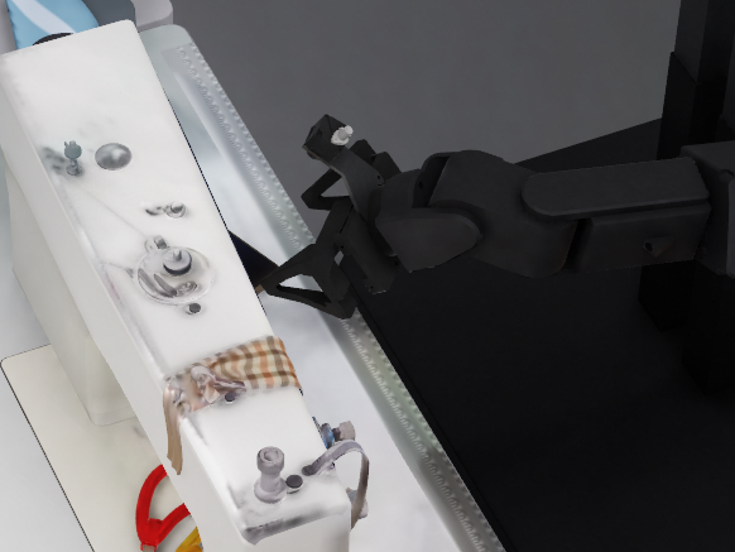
Compute the depth of the surface at [106, 504] in camera coordinates. Roughly is fine. 2.5 metres
For this photo, is the surface at [643, 18] or the brown plaid cloth at [212, 383] closer to the camera? the brown plaid cloth at [212, 383]
What's the range from the camera to the surface at [389, 200]? Roughly is fine. 2.5 metres
Distance from camera: which is greater, the surface at [608, 39] or the surface at [503, 235]? the surface at [608, 39]
Find the distance between the surface at [387, 65] and the camera. Roughly is fine. 3.9 metres
How far back from the lens is the surface at [724, 336]? Roughly is fine. 3.2 metres
